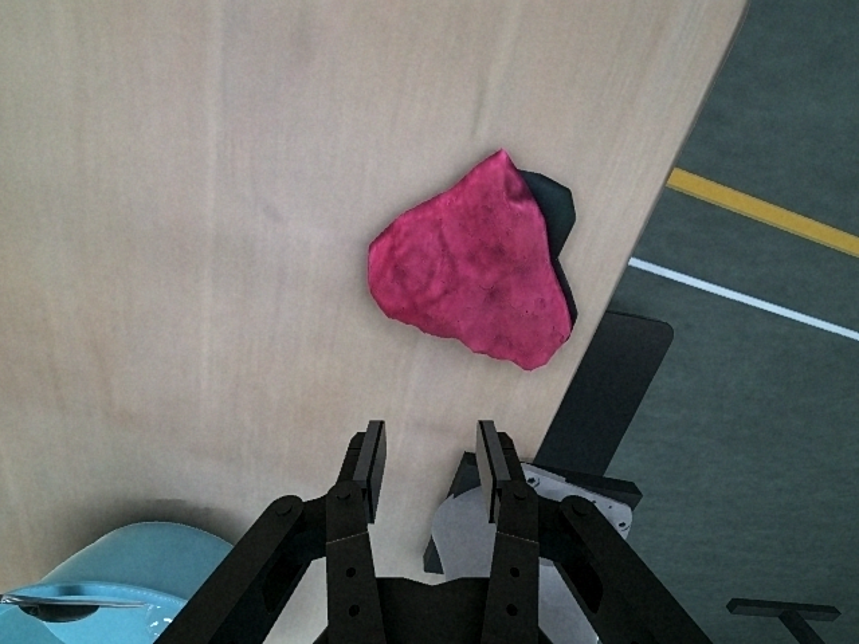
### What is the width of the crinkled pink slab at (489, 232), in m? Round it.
0.15 m

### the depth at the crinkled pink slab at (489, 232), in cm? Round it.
It's roughly 26 cm from the lens.

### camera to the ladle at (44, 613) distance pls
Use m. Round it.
Depth: 0.26 m.

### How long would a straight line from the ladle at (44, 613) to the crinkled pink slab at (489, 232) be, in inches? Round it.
Roughly 17 in in a straight line.

